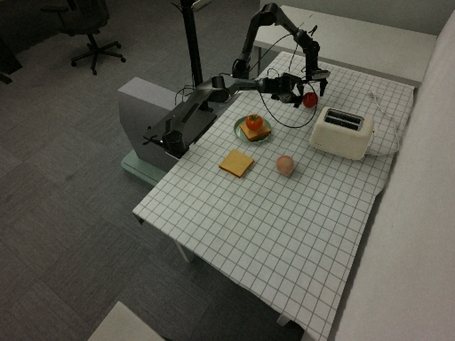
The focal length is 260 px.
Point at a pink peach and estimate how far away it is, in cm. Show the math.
Pixel: (282, 165)
Edges: (285, 155), (285, 174)
Apparent span = 174 - 155 = 19 px
Real span ≈ 8.0 cm
Depth = focal length · real span / apparent span = 260 · 8.0 / 19 = 109.5 cm
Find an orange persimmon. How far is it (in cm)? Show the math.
Pixel: (257, 122)
Edges: (248, 128), (260, 116)
Apparent span = √((260 - 248)² + (128 - 116)²) = 17 px
Real span ≈ 8.1 cm
Depth = focal length · real span / apparent span = 260 · 8.1 / 17 = 123.9 cm
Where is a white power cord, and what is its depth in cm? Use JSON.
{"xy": [372, 93], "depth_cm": 136.1}
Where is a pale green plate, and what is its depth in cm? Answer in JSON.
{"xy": [243, 139], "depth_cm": 123.8}
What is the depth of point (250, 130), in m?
1.231
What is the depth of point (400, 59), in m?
1.561
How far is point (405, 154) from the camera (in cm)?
101.2
